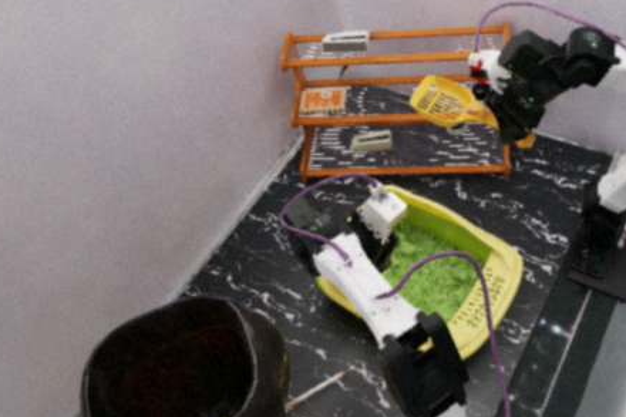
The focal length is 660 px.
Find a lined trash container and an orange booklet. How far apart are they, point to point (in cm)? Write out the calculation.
Lined trash container: at (199, 357), depth ≈ 115.5 cm
Orange booklet: at (325, 98), depth ≈ 154.3 cm
Difference in the image plane ≈ 52.0 cm
Depth difference = 154.3 − 115.5 = 38.8 cm
Distance = √(difference in the image plane² + depth difference²) = √(52.0² + 38.8²) = 64.9 cm
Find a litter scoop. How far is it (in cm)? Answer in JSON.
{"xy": [447, 86], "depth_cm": 130.2}
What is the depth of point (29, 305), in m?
1.107
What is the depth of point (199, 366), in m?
1.165
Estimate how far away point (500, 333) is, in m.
1.278
